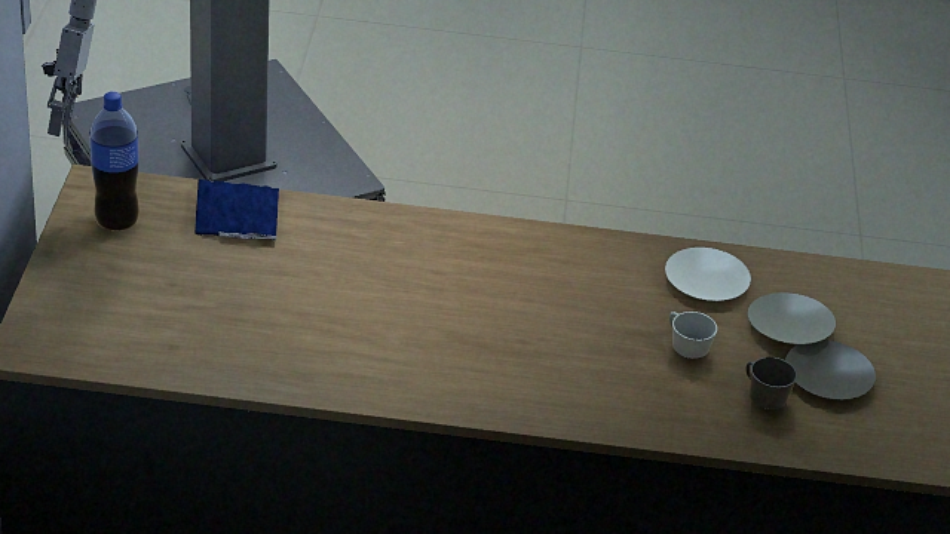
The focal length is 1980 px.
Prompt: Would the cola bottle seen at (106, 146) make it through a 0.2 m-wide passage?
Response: yes

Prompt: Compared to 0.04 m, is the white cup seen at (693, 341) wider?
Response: yes

